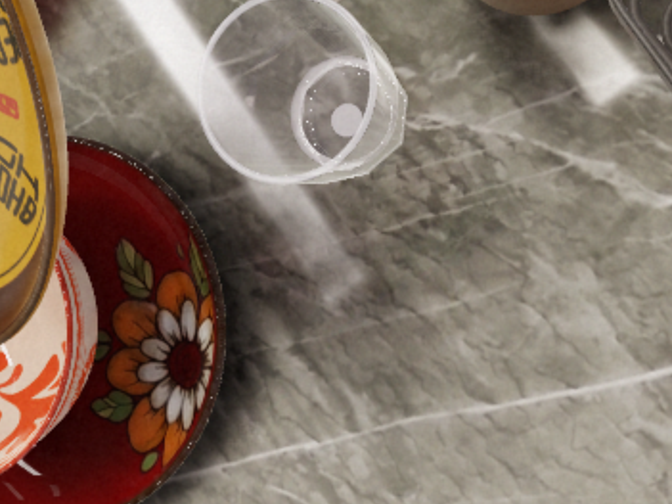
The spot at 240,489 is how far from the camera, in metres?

roughly 0.373 meters

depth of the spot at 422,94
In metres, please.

roughly 0.347 meters

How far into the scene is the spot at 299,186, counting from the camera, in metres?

roughly 0.364 meters

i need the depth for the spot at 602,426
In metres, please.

roughly 0.326 meters

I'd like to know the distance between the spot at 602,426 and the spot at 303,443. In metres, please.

roughly 0.116 meters

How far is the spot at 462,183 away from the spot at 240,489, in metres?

roughly 0.153 meters

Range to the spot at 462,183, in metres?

roughly 0.342 meters

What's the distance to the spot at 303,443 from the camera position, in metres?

roughly 0.364 meters

